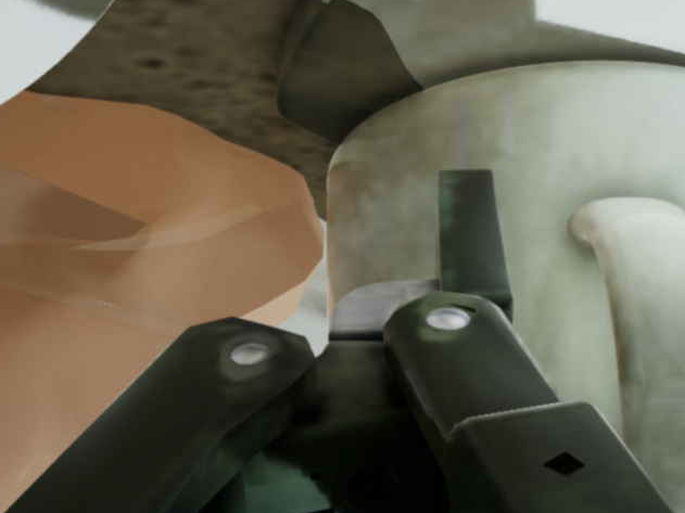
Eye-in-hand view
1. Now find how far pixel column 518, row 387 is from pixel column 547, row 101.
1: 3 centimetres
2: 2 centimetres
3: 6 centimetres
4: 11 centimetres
4
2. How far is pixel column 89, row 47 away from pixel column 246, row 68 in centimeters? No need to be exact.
3 centimetres
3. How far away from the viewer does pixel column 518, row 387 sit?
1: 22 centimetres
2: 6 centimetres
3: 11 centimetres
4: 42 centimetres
3
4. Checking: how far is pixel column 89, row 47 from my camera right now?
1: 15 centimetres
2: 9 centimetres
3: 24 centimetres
3
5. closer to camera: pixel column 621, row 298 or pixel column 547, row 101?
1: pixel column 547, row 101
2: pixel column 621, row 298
2
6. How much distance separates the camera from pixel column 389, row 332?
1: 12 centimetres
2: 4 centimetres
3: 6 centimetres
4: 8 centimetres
1
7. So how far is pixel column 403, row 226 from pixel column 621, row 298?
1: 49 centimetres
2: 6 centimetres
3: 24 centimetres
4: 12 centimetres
2
